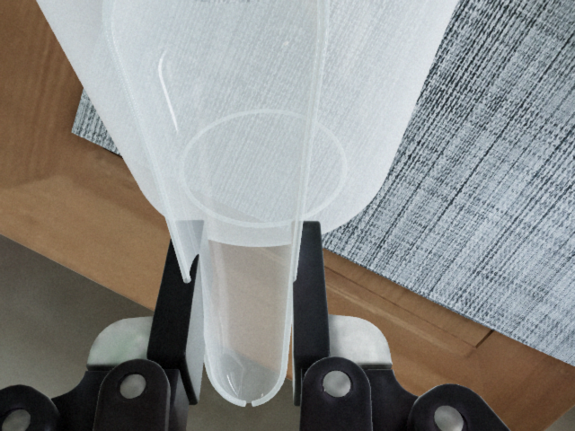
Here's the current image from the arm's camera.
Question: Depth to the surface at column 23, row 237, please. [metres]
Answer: That's 0.321m.

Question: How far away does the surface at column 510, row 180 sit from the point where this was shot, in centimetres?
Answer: 26.6cm from the camera.

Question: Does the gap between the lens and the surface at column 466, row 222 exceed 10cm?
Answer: yes

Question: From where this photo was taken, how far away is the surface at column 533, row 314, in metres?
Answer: Maybe 0.299m.

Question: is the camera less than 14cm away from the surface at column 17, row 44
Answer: no

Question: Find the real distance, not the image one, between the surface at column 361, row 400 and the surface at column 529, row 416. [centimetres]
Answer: About 30.8cm.

